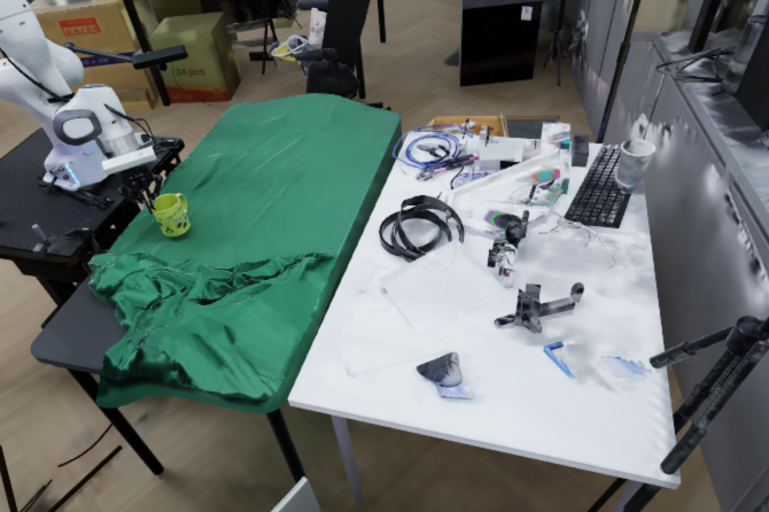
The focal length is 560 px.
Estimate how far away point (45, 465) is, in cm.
205.1
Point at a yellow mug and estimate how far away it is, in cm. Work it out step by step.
Location: (170, 220)
Opposite edges: (164, 195), (183, 233)
Size in the image = sqrt((183 - 164)**2 + (233 - 195)**2) = 42 px
Actual size ~ 12.5 cm
Depth = focal length * actual size / size in the image = 560 * 12.5 / 42 = 166.7 cm
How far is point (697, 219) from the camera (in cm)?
190.5
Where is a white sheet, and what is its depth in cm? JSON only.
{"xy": [422, 295], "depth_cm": 144.6}
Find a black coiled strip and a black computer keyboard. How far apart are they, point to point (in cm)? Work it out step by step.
Black coiled strip: pixel (412, 251), depth ~ 153.1 cm
Black computer keyboard: pixel (610, 204), depth ~ 161.9 cm
Difference in the image plane ~ 59.9 cm
Depth difference = 161.9 - 153.1 = 8.8 cm
Straight-line distance = sqrt(difference in the image plane**2 + depth difference**2) = sqrt(59.9**2 + 8.8**2) = 60.5 cm
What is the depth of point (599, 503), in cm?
161.9
